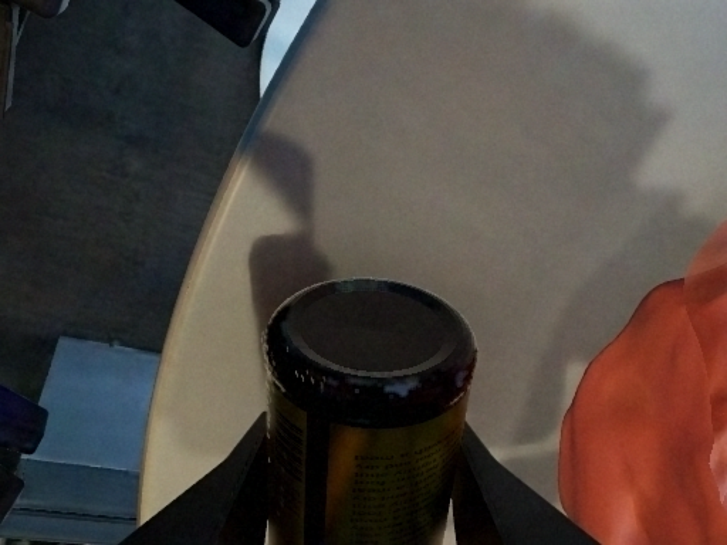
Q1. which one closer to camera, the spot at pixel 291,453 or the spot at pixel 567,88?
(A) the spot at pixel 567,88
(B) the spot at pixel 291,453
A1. B

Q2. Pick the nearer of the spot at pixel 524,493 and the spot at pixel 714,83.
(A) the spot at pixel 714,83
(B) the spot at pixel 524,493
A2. B

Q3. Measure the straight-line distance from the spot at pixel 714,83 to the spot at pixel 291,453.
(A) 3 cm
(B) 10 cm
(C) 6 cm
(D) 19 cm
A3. D

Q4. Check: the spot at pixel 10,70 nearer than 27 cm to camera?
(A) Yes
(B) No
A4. A

